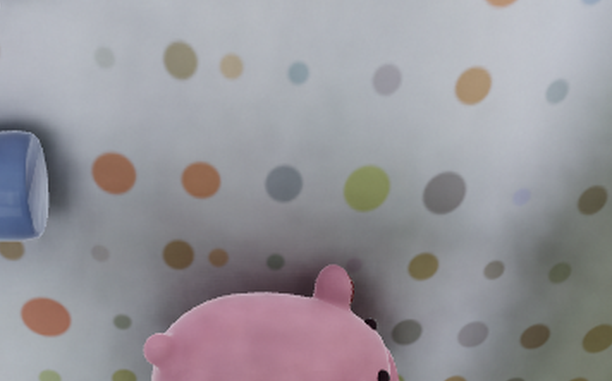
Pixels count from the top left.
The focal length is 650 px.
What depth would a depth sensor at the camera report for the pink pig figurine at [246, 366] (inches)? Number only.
4.2

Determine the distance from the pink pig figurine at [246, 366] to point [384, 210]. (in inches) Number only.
1.6

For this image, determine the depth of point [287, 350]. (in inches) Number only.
4.3

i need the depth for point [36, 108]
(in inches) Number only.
4.3

